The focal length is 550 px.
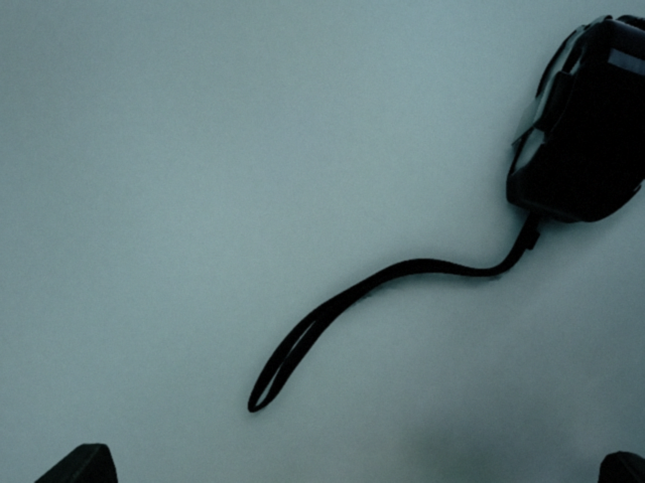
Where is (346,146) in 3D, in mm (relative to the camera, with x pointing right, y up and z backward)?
(13, 51, -292)

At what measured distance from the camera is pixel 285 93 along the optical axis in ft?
0.972

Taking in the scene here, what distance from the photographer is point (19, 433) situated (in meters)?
0.277

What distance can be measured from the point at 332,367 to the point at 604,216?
0.476 ft

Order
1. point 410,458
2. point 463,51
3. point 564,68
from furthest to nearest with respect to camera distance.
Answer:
point 463,51
point 410,458
point 564,68

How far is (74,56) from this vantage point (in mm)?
300

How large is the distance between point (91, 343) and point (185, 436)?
0.223 ft

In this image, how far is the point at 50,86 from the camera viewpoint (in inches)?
11.75

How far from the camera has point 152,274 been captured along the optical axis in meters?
0.286

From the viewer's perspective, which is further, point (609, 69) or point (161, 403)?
point (161, 403)

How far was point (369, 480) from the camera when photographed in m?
0.272

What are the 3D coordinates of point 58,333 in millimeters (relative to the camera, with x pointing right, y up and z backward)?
(-136, -48, -283)

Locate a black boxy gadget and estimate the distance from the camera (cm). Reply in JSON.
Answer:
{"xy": [599, 126], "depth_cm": 21.0}

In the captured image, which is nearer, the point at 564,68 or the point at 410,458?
the point at 564,68

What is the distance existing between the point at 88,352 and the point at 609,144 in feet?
0.850

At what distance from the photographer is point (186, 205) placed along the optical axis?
0.290m

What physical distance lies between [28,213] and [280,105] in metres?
0.145

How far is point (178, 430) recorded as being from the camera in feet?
0.907
